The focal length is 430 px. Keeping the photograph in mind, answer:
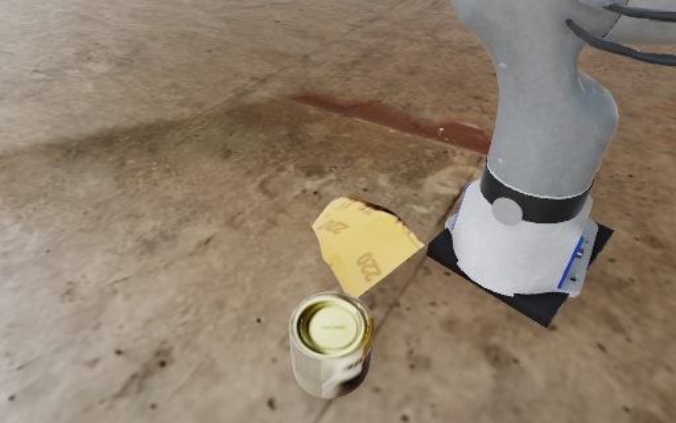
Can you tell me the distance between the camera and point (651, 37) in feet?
1.14

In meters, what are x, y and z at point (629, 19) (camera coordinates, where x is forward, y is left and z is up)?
(0.330, -0.225, 0.148)

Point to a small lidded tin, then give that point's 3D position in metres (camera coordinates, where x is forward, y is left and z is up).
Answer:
[325,384], at (0.416, 0.012, -0.168)

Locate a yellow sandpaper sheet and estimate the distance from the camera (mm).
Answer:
(355,234), 550 mm

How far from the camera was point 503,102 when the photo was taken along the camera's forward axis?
1.387ft

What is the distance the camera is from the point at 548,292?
51.1 centimetres

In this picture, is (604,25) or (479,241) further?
(479,241)

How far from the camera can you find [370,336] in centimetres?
41.2

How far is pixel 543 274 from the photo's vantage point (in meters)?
0.50

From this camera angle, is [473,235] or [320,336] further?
[473,235]

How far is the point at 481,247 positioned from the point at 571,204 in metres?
0.11

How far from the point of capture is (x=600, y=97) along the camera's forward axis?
39.3 centimetres

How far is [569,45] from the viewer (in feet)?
1.14

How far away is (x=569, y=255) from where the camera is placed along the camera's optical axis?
0.48 meters

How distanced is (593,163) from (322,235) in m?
0.32

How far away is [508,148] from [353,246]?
218 millimetres

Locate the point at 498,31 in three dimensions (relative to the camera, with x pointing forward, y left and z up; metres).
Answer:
(0.356, -0.134, 0.150)

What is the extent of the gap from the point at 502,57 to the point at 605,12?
3.15 inches

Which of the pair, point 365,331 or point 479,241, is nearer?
point 365,331
